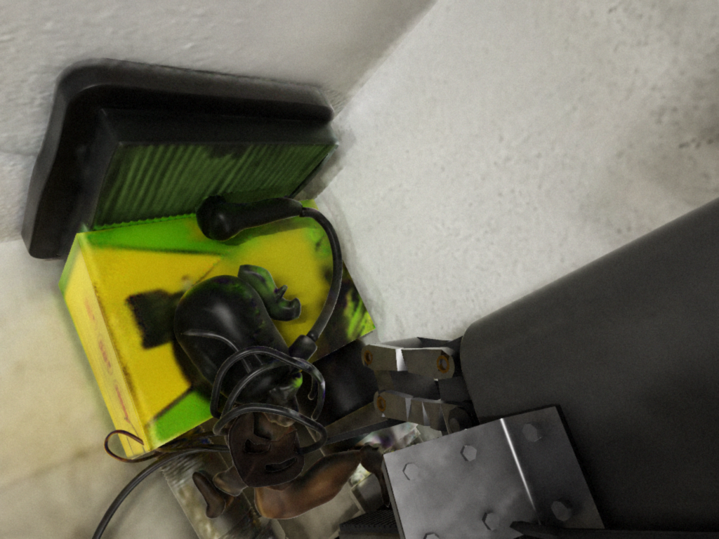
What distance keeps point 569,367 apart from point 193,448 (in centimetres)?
18.3

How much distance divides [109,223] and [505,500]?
0.213m

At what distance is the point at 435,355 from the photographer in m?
0.152

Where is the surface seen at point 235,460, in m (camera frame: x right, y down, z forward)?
(-0.056, 0.087, 0.200)

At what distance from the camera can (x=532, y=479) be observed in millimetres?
113

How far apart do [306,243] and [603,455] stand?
0.738ft

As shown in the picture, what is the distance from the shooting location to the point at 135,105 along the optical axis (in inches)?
7.06

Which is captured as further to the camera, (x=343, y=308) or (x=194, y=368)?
(x=343, y=308)

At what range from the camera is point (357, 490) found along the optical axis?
0.817 feet

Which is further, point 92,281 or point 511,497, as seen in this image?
point 92,281

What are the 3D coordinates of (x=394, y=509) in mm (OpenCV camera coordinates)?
(10, 66, 121)

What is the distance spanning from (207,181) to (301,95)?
6.7 centimetres

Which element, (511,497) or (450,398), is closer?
(511,497)

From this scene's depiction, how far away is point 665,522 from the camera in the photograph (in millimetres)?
91

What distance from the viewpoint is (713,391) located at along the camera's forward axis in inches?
3.28

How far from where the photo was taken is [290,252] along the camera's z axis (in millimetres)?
286

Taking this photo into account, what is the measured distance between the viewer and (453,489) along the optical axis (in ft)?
0.366
